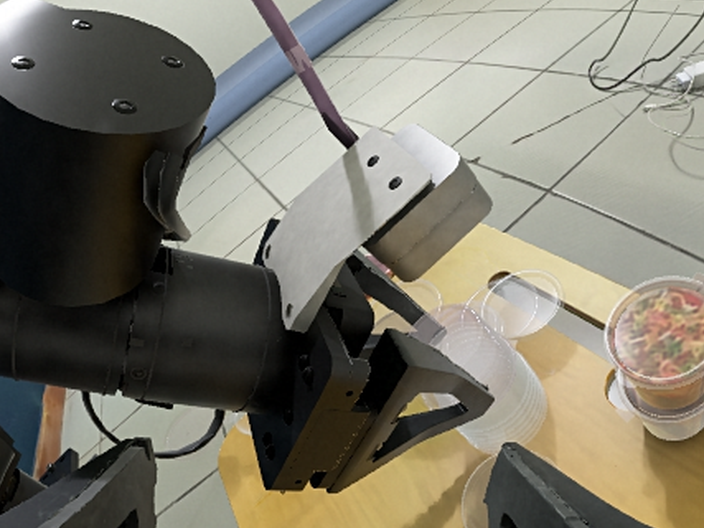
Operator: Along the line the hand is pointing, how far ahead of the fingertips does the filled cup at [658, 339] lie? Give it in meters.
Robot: 0.083
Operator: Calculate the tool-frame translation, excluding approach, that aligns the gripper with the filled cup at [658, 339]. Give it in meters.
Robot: right by 0.133 and down by 0.024
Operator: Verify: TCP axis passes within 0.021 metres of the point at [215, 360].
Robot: No
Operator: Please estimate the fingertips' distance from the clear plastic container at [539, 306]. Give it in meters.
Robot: 0.232
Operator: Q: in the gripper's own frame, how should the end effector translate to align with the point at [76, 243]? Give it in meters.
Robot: left by 0.057 and up by 0.033
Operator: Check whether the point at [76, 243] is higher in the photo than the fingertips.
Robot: Yes
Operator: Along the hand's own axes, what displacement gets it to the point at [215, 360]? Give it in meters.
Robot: left by 0.036, down by 0.022 and forward by 0.070
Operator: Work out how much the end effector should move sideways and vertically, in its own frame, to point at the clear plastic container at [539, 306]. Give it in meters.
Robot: right by 0.125 and down by 0.063
